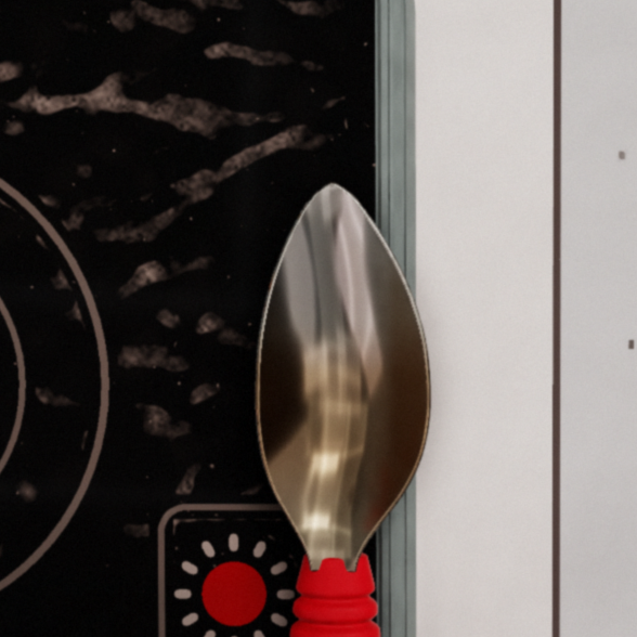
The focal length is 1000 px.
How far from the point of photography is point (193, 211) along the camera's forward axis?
191 mm

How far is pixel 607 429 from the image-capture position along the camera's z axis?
18.7 centimetres

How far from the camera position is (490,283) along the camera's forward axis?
0.626ft

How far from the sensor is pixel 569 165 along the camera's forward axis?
0.190m

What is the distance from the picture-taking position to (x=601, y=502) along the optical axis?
0.612 ft

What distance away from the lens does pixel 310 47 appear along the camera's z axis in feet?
0.625

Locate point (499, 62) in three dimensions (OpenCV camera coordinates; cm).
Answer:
(3.5, -4.9, 19.3)

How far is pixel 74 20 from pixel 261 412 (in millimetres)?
83

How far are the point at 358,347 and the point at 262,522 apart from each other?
0.125ft

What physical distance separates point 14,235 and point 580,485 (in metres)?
0.118

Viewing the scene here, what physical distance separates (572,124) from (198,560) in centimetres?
10.9

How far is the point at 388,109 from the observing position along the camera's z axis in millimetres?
188

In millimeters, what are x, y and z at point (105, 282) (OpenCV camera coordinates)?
(-40, -7, 192)

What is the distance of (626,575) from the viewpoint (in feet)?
0.609
